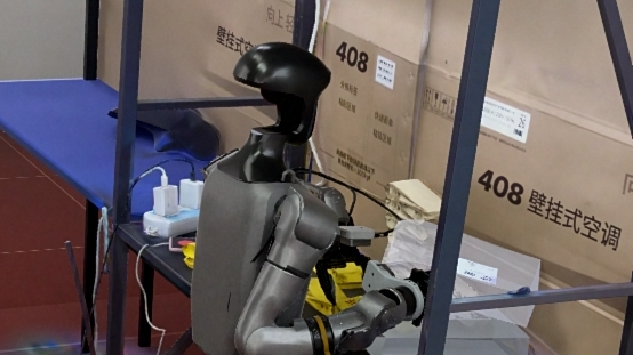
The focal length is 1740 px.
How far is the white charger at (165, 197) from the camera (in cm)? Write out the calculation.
Physical span ≈ 8.0 cm
Edges: (165, 174), (165, 216)
Span in the image = 216 − 174 = 42 px
Distance = focal length × physical span / span in the image = 1740 × 8.0 / 42 = 331.4 cm
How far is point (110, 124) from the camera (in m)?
4.114
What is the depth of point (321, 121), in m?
3.447
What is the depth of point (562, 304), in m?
2.787
